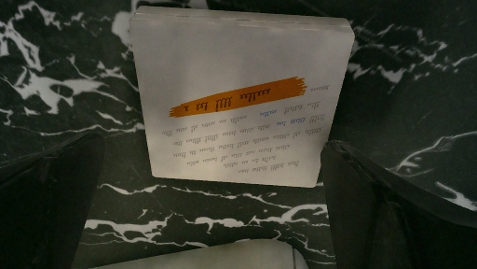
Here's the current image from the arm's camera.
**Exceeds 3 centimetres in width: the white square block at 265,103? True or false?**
true

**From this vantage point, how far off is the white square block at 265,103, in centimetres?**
14.0

